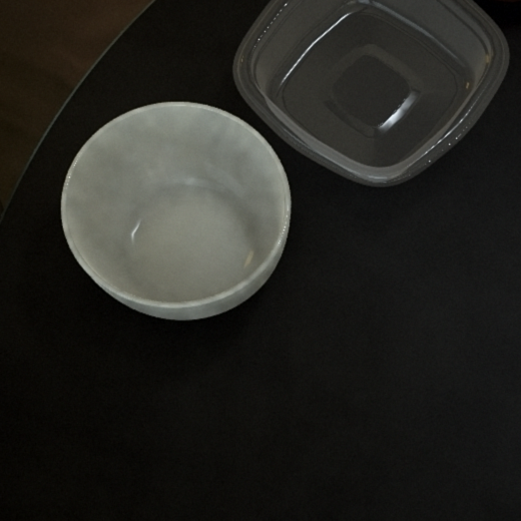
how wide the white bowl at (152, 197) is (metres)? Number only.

0.16

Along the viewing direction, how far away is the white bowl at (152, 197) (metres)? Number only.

1.73

